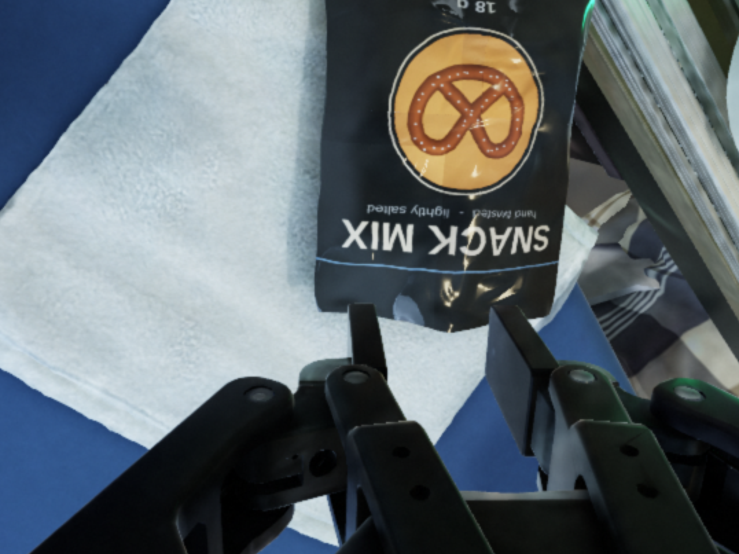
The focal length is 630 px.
find the forward offset of pixel column 305, row 15 from the fingertips along the gripper's axis
1) 179 mm
2) 128 mm
=> 2)
Compute the distance along the gripper's forward axis from the finger tips to pixel column 29, row 353.
1) 95 mm
2) 186 mm
=> 1)
Quick one: is pixel column 305, row 15 leftward of the tool tip?
1) No
2) Yes
=> 2)
Project the fingertip-to-pixel column 44, row 138 vector onto the approach axis: how long is it?
1) 105 mm
2) 66 mm
3) 41 mm
4) 168 mm
=> 1)
Pixel column 44, row 138: does the gripper go up or down in its camera picture to point straight at it?
1) down
2) up
=> 2)
